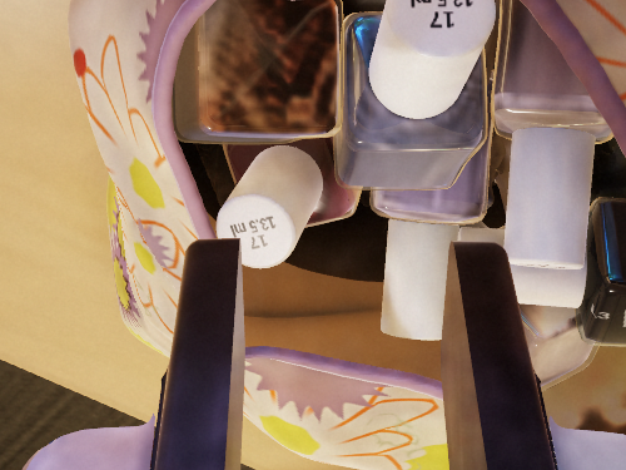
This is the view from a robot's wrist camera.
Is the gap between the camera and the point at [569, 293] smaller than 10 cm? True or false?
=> false
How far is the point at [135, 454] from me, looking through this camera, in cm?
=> 8.4
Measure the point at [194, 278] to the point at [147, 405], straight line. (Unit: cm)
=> 27.9
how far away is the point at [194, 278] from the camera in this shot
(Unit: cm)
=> 10.0
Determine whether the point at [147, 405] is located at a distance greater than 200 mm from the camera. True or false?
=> true
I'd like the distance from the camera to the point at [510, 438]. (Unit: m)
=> 0.082
